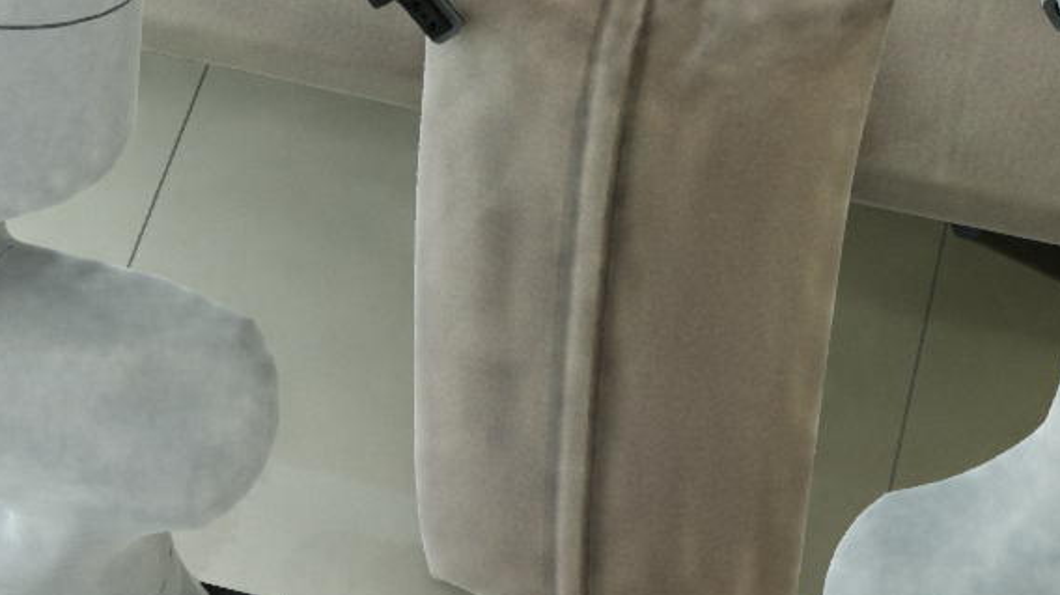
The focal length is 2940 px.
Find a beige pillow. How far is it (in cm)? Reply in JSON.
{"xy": [545, 431], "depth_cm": 182.5}
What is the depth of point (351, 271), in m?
2.17
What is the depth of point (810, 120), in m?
1.71
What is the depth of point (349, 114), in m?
2.25
